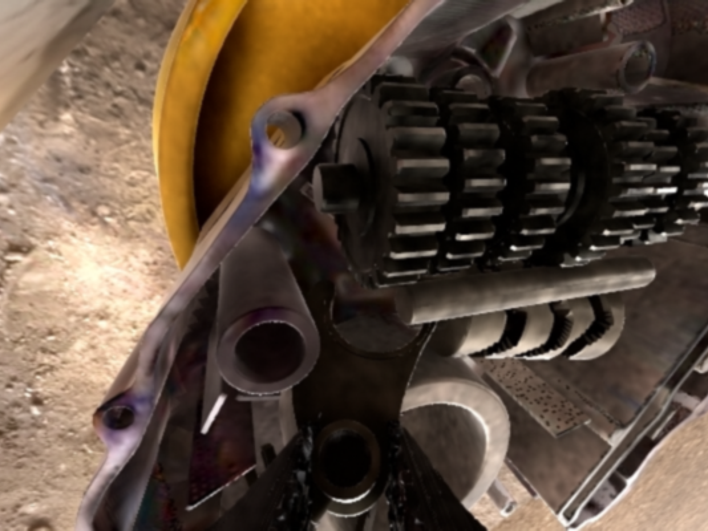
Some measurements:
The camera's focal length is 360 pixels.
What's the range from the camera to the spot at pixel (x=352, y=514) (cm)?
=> 8.1 centimeters.
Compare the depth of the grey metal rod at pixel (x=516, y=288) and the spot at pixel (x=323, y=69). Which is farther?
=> The spot at pixel (x=323, y=69).
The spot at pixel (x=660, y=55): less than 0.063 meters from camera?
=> No.
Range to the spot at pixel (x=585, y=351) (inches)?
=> 4.8 inches.
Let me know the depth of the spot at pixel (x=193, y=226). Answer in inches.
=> 5.4 inches.
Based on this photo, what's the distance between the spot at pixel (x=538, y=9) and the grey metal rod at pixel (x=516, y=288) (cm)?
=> 9.1 centimeters.
